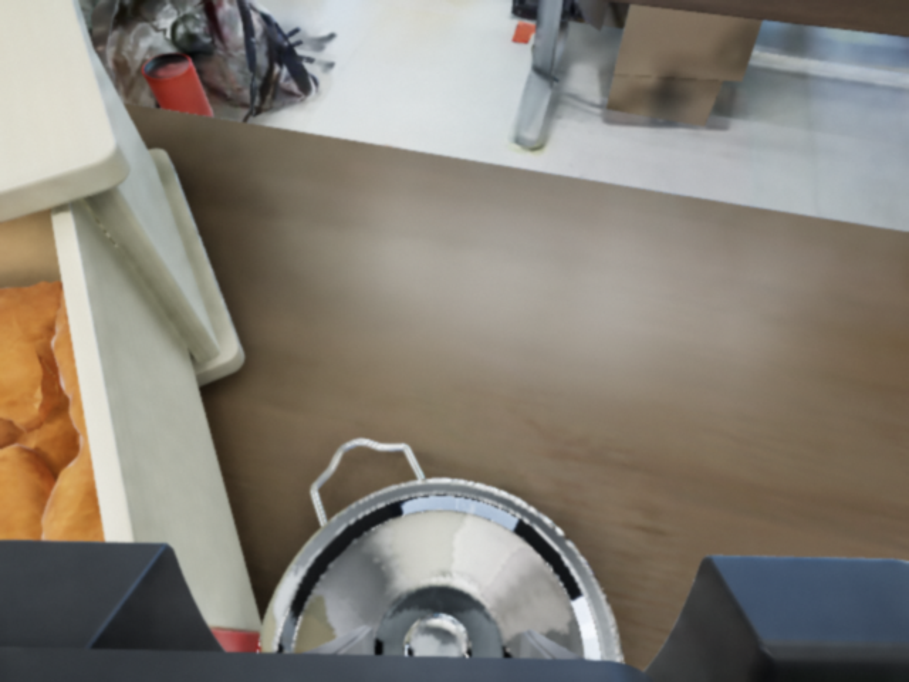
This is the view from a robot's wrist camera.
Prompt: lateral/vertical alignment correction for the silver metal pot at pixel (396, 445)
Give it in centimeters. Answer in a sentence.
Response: The planar move that aligns the end effector with the silver metal pot at pixel (396, 445) is 1.8cm to the left and 2.1cm up.

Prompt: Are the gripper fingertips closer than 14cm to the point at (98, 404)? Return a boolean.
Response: True

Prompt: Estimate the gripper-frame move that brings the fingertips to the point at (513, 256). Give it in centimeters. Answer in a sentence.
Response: The gripper should go 2.8cm to the right, 5.9cm up and 16.5cm forward.

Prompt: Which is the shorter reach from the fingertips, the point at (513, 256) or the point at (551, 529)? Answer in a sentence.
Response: Considering the point at (513, 256) and the point at (551, 529), the one nearest the gripper tips turns out to be the point at (551, 529).

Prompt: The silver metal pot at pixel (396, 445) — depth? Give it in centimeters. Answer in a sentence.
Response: From the viewpoint of this photo, the silver metal pot at pixel (396, 445) is 19.7cm away.

